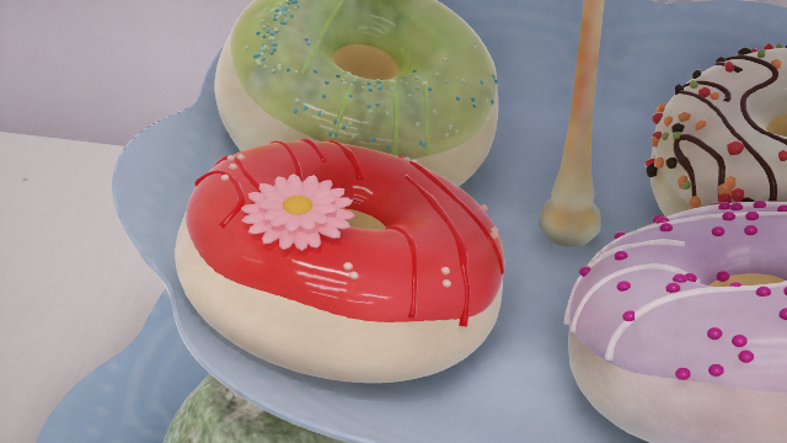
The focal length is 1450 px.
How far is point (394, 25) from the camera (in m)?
0.357
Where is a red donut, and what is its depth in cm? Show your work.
Pixel: (247, 260)
Edge pixels: (180, 224), (501, 300)
Span in pixels = sqrt((501 - 180)**2 + (300 - 224)**2) = 330 px
True span ~ 6.5 cm
Depth = focal length * true span / span in pixels = 1450 * 6.5 / 330 = 28.6 cm
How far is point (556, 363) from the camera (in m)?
0.299
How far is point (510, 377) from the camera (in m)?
0.296
